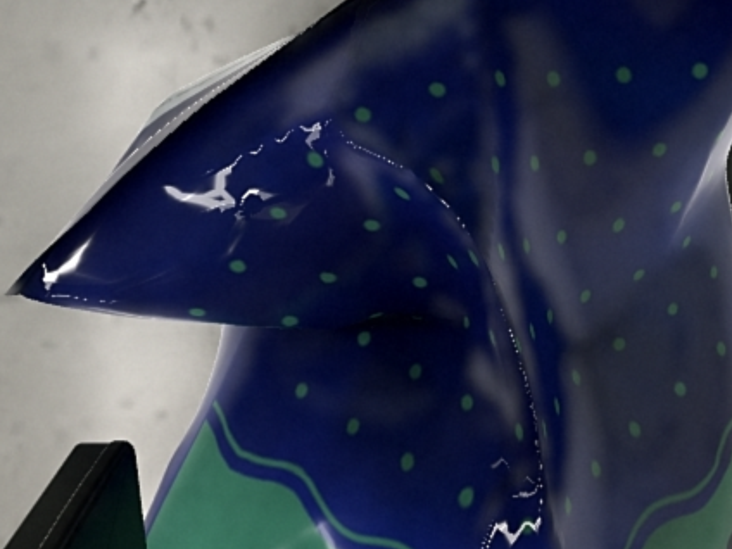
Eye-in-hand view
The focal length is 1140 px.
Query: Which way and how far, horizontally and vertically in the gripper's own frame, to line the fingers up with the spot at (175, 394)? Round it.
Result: left 6 centimetres, then down 2 centimetres
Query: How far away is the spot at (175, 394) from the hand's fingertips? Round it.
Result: 8 centimetres
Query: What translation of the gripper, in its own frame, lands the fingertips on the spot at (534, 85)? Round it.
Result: right 1 centimetre, then up 5 centimetres, then forward 2 centimetres
